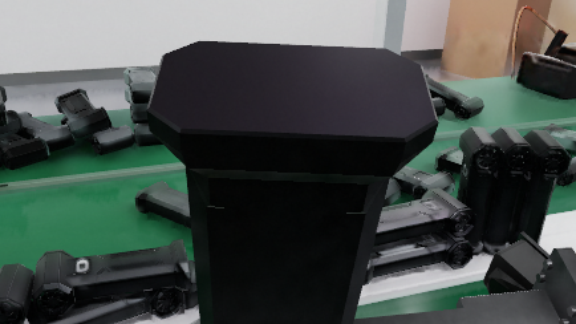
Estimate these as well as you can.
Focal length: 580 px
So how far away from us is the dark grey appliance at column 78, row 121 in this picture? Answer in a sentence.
In this image, the depth of the dark grey appliance at column 78, row 121 is roughly 39.5 inches.

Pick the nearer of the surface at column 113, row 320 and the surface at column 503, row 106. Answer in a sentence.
Between the surface at column 113, row 320 and the surface at column 503, row 106, the one that comes first in depth is the surface at column 113, row 320.

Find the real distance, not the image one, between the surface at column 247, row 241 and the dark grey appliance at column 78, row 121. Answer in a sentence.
The vector from the surface at column 247, row 241 to the dark grey appliance at column 78, row 121 has a length of 36.6 inches.

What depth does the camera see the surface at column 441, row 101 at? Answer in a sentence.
The distance between the camera and the surface at column 441, row 101 comes out to 49.8 inches.

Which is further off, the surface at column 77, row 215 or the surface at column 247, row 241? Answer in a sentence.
From the camera's viewpoint, the farther of the surface at column 77, row 215 and the surface at column 247, row 241 is the surface at column 77, row 215.

